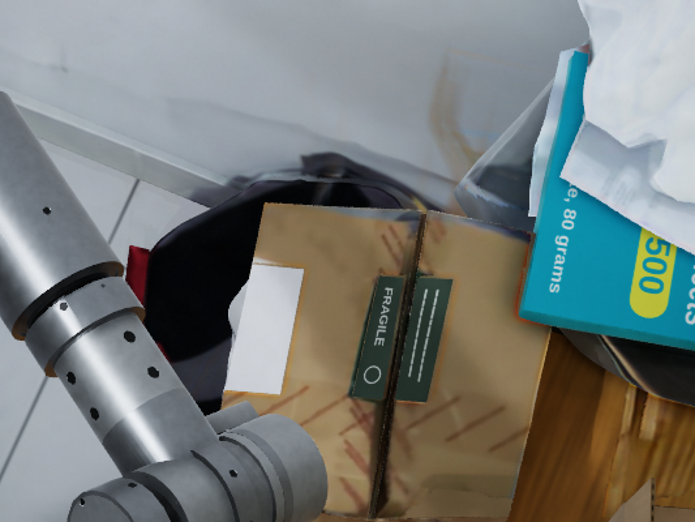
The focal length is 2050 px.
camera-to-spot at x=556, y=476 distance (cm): 165
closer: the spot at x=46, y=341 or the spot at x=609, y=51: spot at x=46, y=341
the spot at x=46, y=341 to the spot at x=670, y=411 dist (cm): 78
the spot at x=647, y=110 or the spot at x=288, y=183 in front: spot at x=647, y=110
